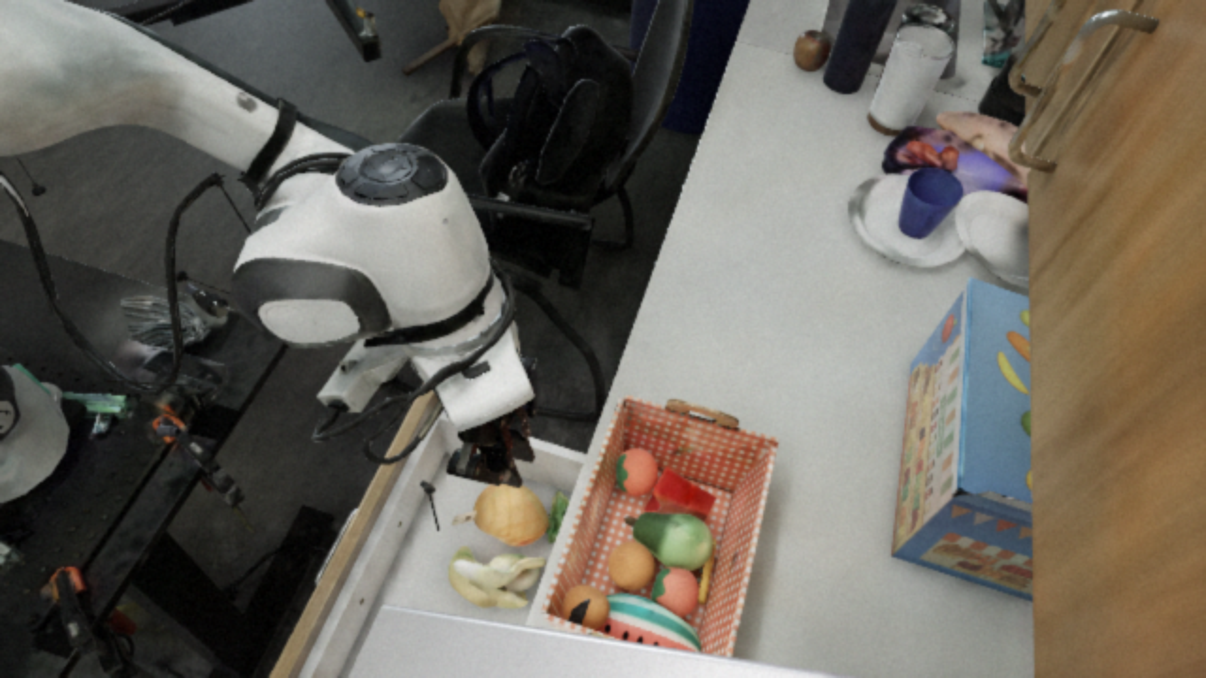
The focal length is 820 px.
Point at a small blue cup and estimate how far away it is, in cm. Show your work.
Pixel: (926, 208)
Opposite edges: (900, 230), (947, 173)
Apparent size = sqrt((947 - 900)^2 + (230 - 173)^2) = 74 px
True size ≈ 10.2 cm
Distance = focal length * true size / apparent size = 820 * 10.2 / 74 = 113.0 cm
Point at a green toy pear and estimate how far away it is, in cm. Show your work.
Pixel: (677, 550)
Opposite edges: (635, 539), (713, 543)
Apparent size = sqrt((713 - 635)^2 + (543 - 539)^2) = 78 px
True size ≈ 8.3 cm
Distance = focal length * true size / apparent size = 820 * 8.3 / 78 = 87.3 cm
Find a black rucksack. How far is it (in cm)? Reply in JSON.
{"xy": [560, 166], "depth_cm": 150.1}
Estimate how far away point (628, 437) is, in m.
0.937
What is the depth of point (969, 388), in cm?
84.7
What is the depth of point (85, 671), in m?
1.585
